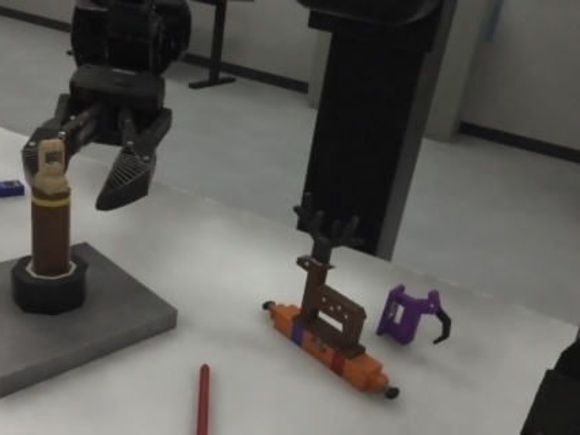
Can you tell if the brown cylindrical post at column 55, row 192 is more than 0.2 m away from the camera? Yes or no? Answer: yes
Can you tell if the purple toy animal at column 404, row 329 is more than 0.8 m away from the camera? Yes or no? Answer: no
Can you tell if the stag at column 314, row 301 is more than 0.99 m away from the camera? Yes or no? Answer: no
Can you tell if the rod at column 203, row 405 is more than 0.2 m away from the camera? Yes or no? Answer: yes
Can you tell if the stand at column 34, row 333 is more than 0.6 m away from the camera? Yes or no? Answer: no
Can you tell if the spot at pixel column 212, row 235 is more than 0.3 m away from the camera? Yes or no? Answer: yes
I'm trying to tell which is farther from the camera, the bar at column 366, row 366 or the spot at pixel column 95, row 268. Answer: The farther one is the spot at pixel column 95, row 268.
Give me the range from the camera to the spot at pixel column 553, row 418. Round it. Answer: 0.19 m from the camera.
